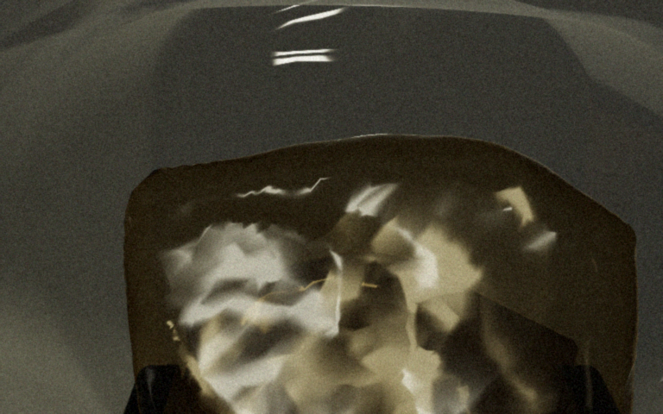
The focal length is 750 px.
**Give me the range from the camera to point (132, 408). Answer in centimetres.**
about 11.2 centimetres

**Distance between point (128, 413) and point (132, 408) please
Answer in centimetres.**
about 0.1 centimetres

**What's the depth to point (128, 413) in centimetres?**
about 11.1 centimetres

